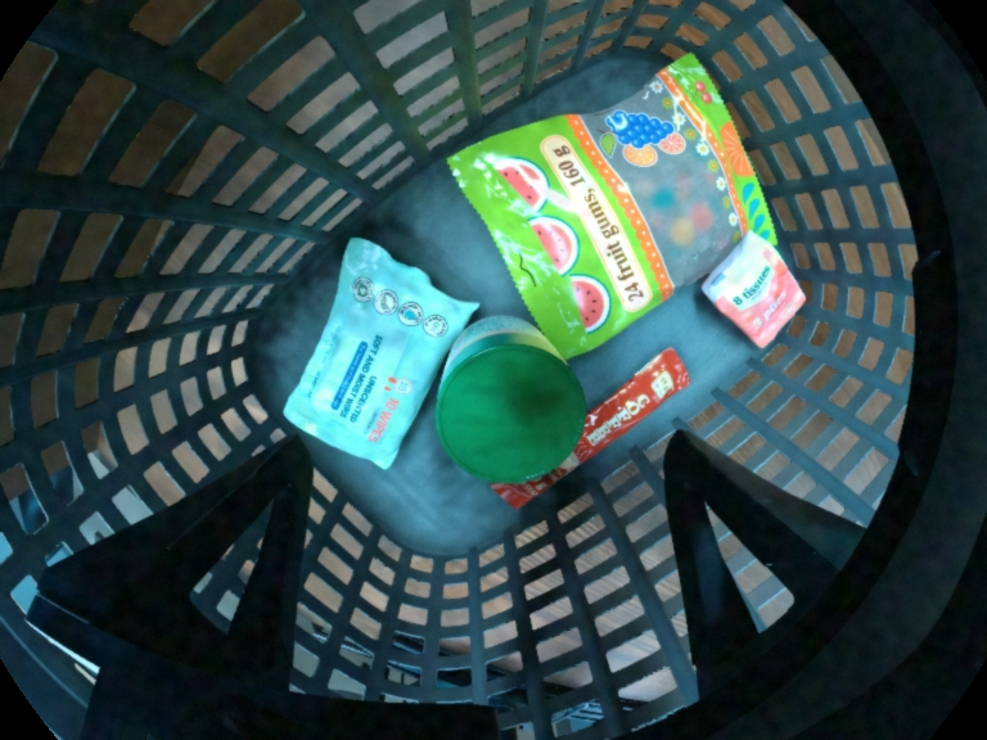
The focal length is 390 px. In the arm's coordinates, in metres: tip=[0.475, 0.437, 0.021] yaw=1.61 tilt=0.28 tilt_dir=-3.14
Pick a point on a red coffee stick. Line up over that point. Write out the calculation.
Red coffee stick: pixel (662, 370)
Where the gripper would land: (480, 381)
Offset right in the image ~ 0.119 m
Offset up in the image ~ -0.016 m (measured parallel to the ground, though from here the point appears above the landing spot)
Image right, in the arm's axes = (cos(yaw), sin(yaw)) = (cos(1.61), sin(1.61)) = (-0.039, 0.999)
Image up, in the arm's axes = (-sin(yaw), cos(yaw)) = (-0.999, -0.039)
Move = offset right * image right + offset up * image up = 0.119 * (-0.039, 0.999) + (-0.016) * (-0.999, -0.039) = (0.011, 0.120) m
Target = tip + move = (0.475, 0.437) + (0.011, 0.120) = (0.486, 0.557) m
Length of the move = sqrt(0.011**2 + 0.120**2) = 0.121 m
Lined up before moving (within 0.02 m)? 0.121 >= 0.02, so no
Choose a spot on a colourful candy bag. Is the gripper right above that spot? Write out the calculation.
Colourful candy bag: pixel (614, 251)
Where the gripper would land: (480, 381)
Offset right in the image ~ 0.073 m
Offset up in the image ~ 0.057 m
Image right, in the arm's axes = (cos(yaw), sin(yaw)) = (cos(1.61), sin(1.61)) = (-0.039, 0.999)
Image up, in the arm's axes = (-sin(yaw), cos(yaw)) = (-0.999, -0.039)
Move = offset right * image right + offset up * image up = 0.073 * (-0.039, 0.999) + 0.057 * (-0.999, -0.039) = (-0.060, 0.071) m
Target = tip + move = (0.475, 0.437) + (-0.060, 0.071) = (0.415, 0.508) m
Length of the move = sqrt((-0.060)**2 + 0.071**2) = 0.093 m
Lined up (within 0.02 m)? 0.093 >= 0.02, so no
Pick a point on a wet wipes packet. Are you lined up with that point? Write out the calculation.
Wet wipes packet: pixel (365, 360)
Where the gripper would land: (480, 381)
Offset right in the image ~ -0.064 m
Offset up in the image ~ -0.007 m (measured parallel to the ground, though from here the point appears above the landing spot)
Image right, in the arm's axes = (cos(yaw), sin(yaw)) = (cos(1.61), sin(1.61)) = (-0.039, 0.999)
Image up, in the arm's axes = (-sin(yaw), cos(yaw)) = (-0.999, -0.039)
Move = offset right * image right + offset up * image up = -0.064 * (-0.039, 0.999) + (-0.007) * (-0.999, -0.039) = (0.009, -0.064) m
Target = tip + move = (0.475, 0.437) + (0.009, -0.064) = (0.484, 0.373) m
Length of the move = sqrt(0.009**2 + (-0.064)**2) = 0.065 m
Lined up (within 0.02 m)? 0.065 >= 0.02, so no
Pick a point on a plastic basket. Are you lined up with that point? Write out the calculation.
Plastic basket: pixel (467, 527)
Where the gripper would land: (480, 381)
Offset right in the image ~ -0.008 m
Offset up in the image ~ -0.147 m
Image right, in the arm's axes = (cos(yaw), sin(yaw)) = (cos(1.61), sin(1.61)) = (-0.039, 0.999)
Image up, in the arm's axes = (-sin(yaw), cos(yaw)) = (-0.999, -0.039)
Move = offset right * image right + offset up * image up = -0.008 * (-0.039, 0.999) + (-0.147) * (-0.999, -0.039) = (0.147, -0.002) m
Target = tip + move = (0.475, 0.437) + (0.147, -0.002) = (0.622, 0.435) m
Length of the move = sqrt(0.147**2 + (-0.002)**2) = 0.147 m
Lined up (within 0.02 m)? 0.147 >= 0.02, so no
